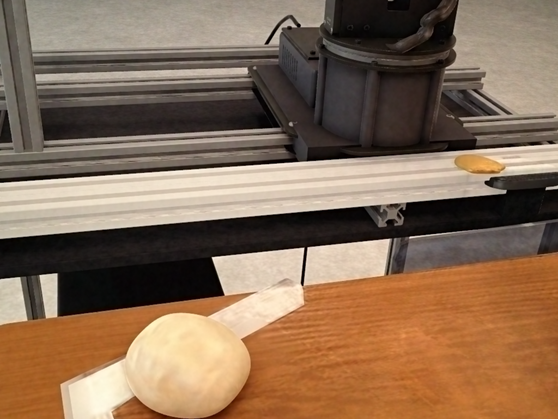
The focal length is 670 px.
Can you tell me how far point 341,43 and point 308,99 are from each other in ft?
0.296

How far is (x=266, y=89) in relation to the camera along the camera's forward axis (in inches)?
23.06

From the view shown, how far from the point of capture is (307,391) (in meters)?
0.298

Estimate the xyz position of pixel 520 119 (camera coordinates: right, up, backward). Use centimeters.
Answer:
(20.9, 7.8, -58.0)

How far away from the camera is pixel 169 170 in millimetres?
537

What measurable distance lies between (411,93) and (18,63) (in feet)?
0.875

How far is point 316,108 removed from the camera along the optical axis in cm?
50.8

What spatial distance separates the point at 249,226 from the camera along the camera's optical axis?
469mm

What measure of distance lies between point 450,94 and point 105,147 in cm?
39.7

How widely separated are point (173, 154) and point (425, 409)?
283mm

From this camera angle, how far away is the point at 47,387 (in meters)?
0.292

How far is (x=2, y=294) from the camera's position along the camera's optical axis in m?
1.398

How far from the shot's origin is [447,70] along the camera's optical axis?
0.685 metres

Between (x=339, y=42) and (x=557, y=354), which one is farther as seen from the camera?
(x=339, y=42)

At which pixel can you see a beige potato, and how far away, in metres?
(185, 364), 0.268 metres

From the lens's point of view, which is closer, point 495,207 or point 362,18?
point 362,18

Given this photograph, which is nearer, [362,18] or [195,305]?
[195,305]

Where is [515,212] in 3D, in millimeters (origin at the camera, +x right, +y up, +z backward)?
(176, -2, -499)
